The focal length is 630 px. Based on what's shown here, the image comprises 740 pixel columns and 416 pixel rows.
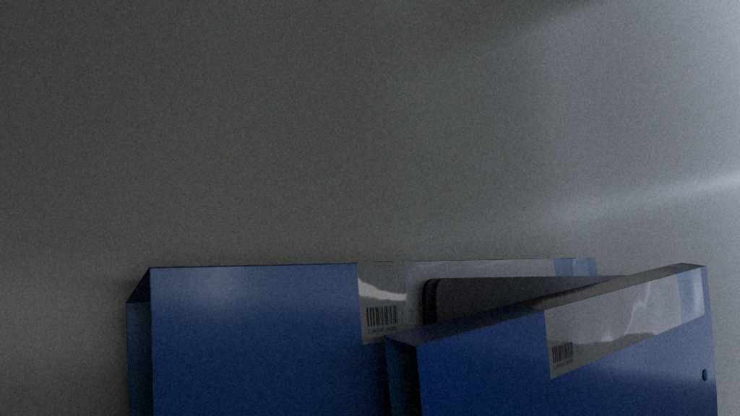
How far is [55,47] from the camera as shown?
215mm

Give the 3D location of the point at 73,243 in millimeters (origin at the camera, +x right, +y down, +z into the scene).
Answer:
(-97, 12, 207)

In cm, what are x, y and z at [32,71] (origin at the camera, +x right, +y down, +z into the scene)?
(-11.1, -4.5, 20.8)

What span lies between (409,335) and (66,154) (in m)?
0.142

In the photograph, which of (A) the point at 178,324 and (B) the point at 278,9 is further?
(B) the point at 278,9

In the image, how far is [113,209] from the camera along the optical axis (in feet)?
0.716

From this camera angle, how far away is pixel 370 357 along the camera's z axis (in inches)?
10.30

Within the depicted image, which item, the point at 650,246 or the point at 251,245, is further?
the point at 650,246

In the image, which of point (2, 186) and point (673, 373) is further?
point (673, 373)

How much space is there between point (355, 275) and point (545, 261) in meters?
0.152

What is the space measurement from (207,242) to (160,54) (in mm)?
74

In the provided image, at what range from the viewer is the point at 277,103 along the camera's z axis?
27.9 cm

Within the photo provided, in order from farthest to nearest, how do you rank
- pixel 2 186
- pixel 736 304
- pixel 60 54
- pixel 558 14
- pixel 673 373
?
1. pixel 736 304
2. pixel 558 14
3. pixel 673 373
4. pixel 60 54
5. pixel 2 186

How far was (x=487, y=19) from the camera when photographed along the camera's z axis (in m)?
0.420

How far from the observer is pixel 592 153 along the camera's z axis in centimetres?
49.1

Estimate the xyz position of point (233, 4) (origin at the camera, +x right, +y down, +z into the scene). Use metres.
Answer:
(-0.059, -0.087, 0.272)

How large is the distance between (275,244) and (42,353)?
0.097 meters

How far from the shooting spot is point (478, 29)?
409 mm

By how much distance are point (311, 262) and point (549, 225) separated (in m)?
0.208

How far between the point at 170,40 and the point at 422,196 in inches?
5.91

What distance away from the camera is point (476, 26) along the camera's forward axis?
1.339 ft

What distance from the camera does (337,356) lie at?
0.818 feet

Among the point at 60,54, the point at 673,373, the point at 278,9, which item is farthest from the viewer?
the point at 673,373
